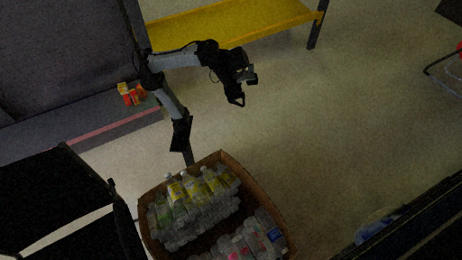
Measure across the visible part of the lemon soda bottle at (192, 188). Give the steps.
Physical span ~ 17.0 cm
Edge pixels: (182, 170), (200, 202)
Span in the image = sqrt((200 - 182)**2 + (202 - 170)**2) = 37 px
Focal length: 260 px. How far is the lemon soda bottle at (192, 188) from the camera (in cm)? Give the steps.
Distance = focal length * physical span / span in the image = 260 * 17.0 / 37 = 119.5 cm
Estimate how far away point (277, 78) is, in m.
2.252
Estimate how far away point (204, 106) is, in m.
2.073
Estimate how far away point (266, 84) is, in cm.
220.9
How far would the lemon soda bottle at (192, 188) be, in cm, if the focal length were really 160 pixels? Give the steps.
Distance = focal length * physical span / span in the image = 160 * 17.0 / 37 = 73.5 cm
